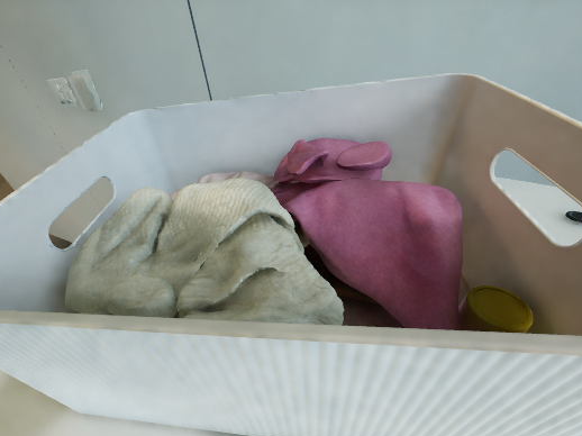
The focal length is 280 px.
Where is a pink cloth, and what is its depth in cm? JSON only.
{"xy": [399, 254], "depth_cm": 21.0}
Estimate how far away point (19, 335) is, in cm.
13.2
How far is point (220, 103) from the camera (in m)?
0.33
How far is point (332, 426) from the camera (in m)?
0.16
